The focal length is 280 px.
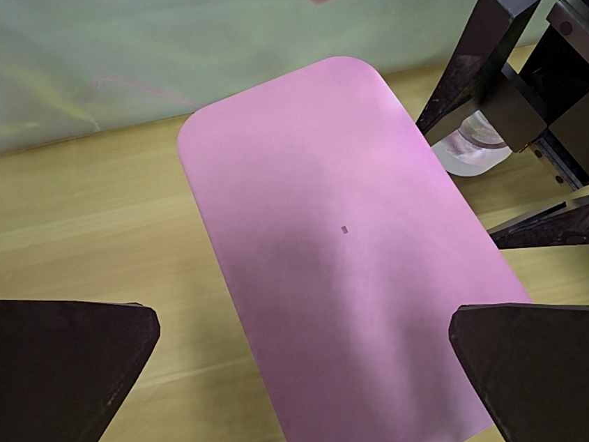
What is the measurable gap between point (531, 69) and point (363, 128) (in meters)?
0.11

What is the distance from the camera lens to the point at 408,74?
0.32 m

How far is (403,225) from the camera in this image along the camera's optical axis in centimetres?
12.6

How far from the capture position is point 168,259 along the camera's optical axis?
274 mm

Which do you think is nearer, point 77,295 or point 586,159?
point 586,159

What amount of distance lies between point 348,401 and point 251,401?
0.530ft

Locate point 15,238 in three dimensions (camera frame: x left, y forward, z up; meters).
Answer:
(0.276, 0.289, -0.017)

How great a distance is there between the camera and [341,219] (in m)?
0.13

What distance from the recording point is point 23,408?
4.7cm

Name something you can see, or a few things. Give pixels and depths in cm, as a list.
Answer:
- pink makeup case (391, 228): 12.7 cm

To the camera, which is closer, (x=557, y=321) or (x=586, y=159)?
(x=557, y=321)

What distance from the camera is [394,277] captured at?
0.397ft

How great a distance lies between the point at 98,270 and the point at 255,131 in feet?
0.76

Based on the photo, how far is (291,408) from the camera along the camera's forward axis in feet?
0.36

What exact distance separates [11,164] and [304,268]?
0.37m

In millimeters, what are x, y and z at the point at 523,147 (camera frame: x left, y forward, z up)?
(-148, 170, 48)

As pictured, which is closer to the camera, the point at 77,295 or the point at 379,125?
the point at 379,125

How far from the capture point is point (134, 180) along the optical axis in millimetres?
299
